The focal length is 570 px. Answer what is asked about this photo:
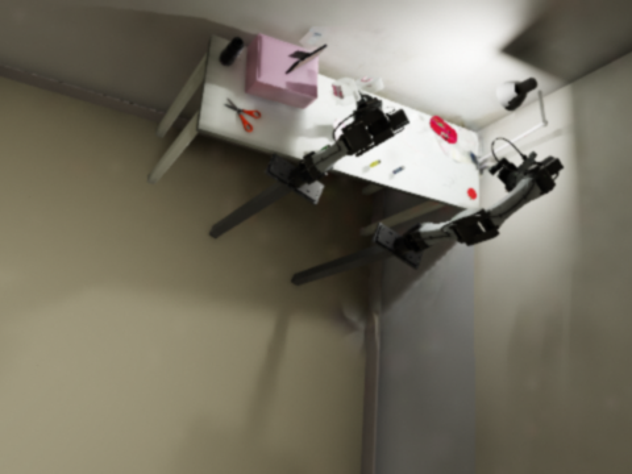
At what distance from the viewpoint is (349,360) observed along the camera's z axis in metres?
2.800

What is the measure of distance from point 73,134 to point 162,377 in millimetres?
1092

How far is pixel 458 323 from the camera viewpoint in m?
2.359

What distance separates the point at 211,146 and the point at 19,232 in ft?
3.069

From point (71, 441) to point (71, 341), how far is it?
1.230 ft

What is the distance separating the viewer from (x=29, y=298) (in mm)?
2139

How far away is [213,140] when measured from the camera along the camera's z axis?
2.693m

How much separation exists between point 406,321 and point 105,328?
52.17 inches

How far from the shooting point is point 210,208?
260.4cm

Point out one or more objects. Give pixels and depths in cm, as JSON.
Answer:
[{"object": "pink box", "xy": [271, 55], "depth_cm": 187.3}, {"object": "clear plastic container", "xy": [345, 96], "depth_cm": 189.2}, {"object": "black tapered cylinder", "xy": [228, 58], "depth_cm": 184.8}]

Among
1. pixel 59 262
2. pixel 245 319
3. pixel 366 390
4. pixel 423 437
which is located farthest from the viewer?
pixel 366 390

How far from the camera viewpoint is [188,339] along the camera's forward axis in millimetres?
2420

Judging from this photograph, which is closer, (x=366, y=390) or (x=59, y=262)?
(x=59, y=262)

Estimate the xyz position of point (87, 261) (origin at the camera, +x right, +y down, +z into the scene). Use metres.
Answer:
(-0.936, 0.100, 2.278)

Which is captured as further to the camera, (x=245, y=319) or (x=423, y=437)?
(x=245, y=319)

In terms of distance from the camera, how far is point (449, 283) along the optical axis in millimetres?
2455

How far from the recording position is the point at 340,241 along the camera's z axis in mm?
2929

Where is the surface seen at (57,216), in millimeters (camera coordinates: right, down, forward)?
(-1054, -83, 2257)
